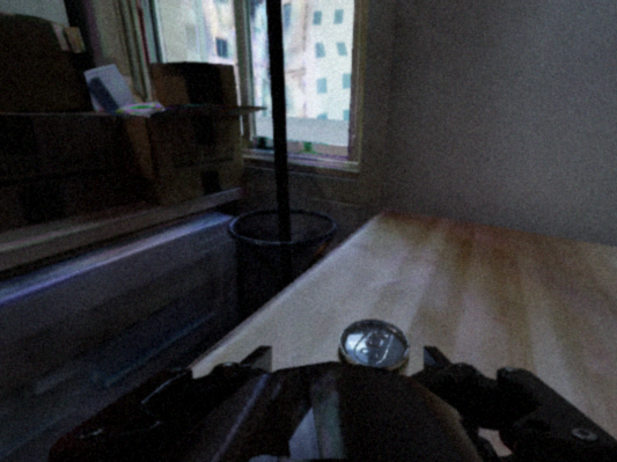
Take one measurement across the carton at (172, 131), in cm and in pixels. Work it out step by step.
True span ≈ 38.3 cm
Opposite edges: (120, 141), (240, 118)
Span in the image = √((240 − 120)² + (141 − 118)²) = 122 px
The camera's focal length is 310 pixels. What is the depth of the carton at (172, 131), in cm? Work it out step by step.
Distance = focal length × true span / span in the image = 310 × 38.3 / 122 = 97.3 cm
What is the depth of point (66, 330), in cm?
70.4
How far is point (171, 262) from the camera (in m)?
0.912
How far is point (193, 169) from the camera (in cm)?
102.2
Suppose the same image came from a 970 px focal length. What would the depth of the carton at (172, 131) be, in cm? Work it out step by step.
Distance = focal length × true span / span in the image = 970 × 38.3 / 122 = 304.5 cm
